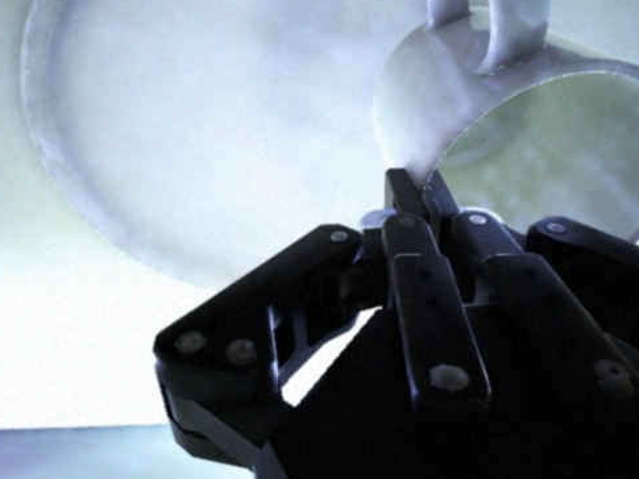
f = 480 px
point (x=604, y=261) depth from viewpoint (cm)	10.8
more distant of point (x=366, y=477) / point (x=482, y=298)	point (x=482, y=298)
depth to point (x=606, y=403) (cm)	6.9
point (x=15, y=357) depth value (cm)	45.0
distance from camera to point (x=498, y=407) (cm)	7.6
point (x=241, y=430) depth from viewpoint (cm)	8.1
